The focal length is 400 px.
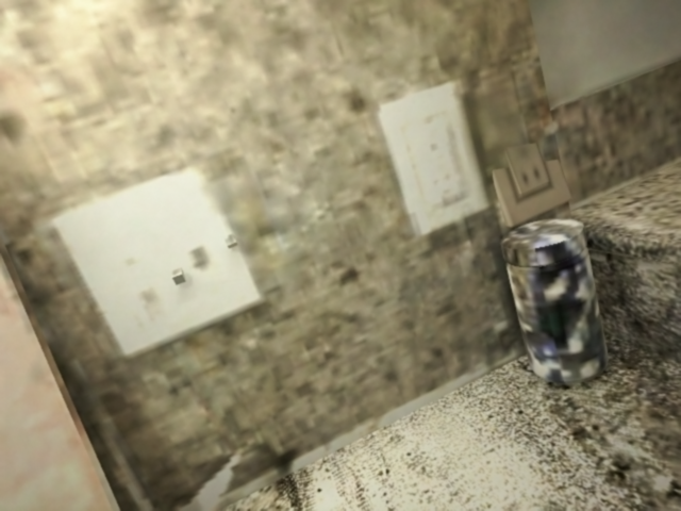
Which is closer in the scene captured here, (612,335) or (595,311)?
(595,311)

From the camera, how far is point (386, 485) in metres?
0.315

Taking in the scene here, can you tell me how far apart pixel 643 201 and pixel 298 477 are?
39.9cm

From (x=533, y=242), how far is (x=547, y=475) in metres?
0.171

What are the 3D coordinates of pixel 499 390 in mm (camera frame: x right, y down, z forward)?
(147, 125, 373)

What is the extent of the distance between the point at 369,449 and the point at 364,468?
0.021m

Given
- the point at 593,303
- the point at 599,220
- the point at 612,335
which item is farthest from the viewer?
the point at 612,335

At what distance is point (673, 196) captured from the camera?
14.05 inches

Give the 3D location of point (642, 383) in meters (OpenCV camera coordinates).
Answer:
(0.243, 0.103, 0.324)

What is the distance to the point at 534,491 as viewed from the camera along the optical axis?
0.888 ft

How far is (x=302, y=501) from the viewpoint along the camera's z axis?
1.078 ft

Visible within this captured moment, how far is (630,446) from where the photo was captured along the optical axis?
10.92 inches

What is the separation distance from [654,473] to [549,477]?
0.061 metres

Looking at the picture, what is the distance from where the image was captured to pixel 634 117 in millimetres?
411

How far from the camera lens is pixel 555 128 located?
39.0 centimetres

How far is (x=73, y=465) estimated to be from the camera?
26.3 cm

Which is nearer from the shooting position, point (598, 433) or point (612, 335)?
point (598, 433)
